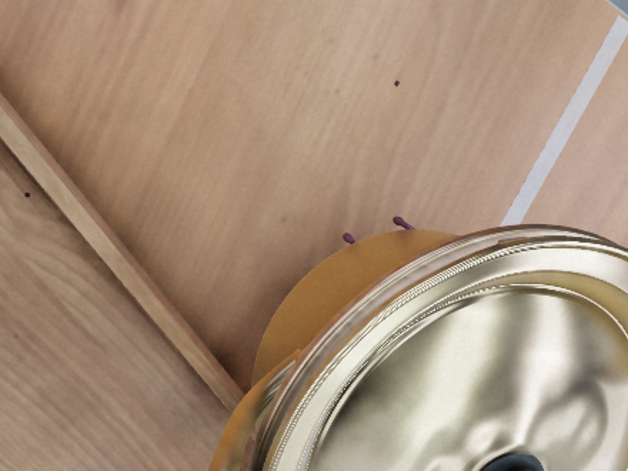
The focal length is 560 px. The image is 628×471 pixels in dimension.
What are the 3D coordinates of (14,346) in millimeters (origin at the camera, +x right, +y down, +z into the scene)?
(-135, 50, 230)

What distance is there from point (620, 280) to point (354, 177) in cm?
12.8

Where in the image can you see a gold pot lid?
(517, 466)

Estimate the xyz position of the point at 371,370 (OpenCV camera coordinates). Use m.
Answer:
(0.015, 0.040, 0.173)

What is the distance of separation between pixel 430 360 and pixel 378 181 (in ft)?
0.442

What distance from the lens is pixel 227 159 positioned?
25.8 centimetres

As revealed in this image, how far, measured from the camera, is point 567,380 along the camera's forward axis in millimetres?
196

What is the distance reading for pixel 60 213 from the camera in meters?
0.223

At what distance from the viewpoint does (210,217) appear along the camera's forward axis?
0.861 feet

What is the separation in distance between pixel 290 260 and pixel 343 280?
8.5cm

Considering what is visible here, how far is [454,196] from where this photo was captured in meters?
0.316

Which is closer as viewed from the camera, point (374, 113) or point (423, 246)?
point (423, 246)

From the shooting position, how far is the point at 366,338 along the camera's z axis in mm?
161

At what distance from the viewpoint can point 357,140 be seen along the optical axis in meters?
0.283

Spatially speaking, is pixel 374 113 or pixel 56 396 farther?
pixel 374 113

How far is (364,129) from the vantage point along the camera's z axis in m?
0.283

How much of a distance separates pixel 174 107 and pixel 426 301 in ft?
0.466
